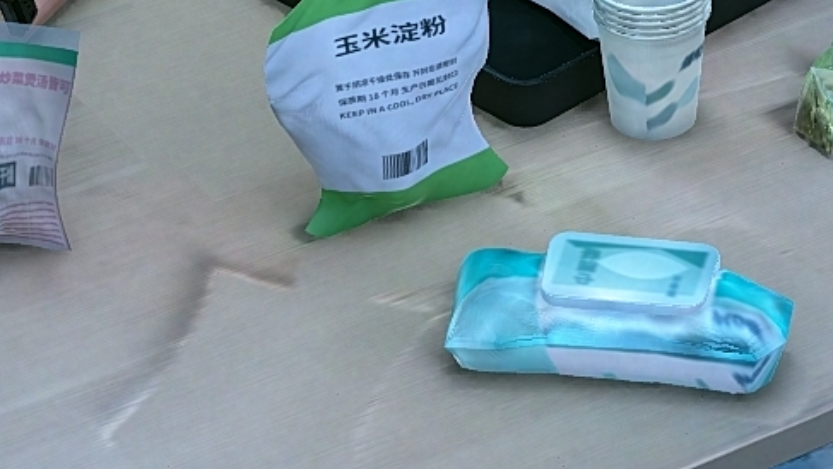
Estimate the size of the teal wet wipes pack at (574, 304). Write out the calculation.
Real size ≈ 19.5 cm
Edges: (453, 294), (790, 324)
Apparent size = √((790 - 453)² + (324 - 294)²) = 338 px
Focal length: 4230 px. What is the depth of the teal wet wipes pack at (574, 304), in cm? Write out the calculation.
Distance = focal length · real size / apparent size = 4230 · 19.5 / 338 = 244.0 cm
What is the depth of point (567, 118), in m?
2.661
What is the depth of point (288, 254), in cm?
254.7
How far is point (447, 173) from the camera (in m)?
2.577
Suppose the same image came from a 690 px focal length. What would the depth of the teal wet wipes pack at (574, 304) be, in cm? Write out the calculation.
Distance = focal length · real size / apparent size = 690 · 19.5 / 338 = 39.8 cm
